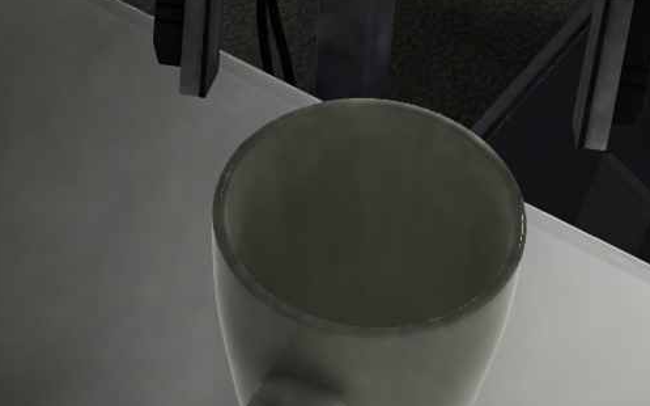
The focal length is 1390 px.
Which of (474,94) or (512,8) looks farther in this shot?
(512,8)

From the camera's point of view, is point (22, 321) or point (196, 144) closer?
point (22, 321)

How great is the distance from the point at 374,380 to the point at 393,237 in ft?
0.233

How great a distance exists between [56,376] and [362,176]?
0.115m

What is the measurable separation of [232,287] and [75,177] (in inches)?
6.46

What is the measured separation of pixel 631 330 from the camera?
16.60 inches

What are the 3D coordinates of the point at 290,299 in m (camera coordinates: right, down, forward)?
(-0.009, 0.026, 0.374)

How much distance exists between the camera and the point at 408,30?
184.5 cm

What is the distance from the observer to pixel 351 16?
3.477 feet

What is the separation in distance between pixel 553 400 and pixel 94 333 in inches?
5.35

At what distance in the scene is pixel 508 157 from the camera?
1.406 metres

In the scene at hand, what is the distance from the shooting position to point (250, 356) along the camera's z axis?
0.314m

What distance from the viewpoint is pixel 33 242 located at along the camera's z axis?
436 mm

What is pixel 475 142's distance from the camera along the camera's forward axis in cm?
32.7

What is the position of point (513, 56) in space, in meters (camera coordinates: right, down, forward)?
(0.247, -0.191, 1.820)

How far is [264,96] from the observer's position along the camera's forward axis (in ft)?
1.581

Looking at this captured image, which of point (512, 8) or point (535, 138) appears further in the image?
point (512, 8)
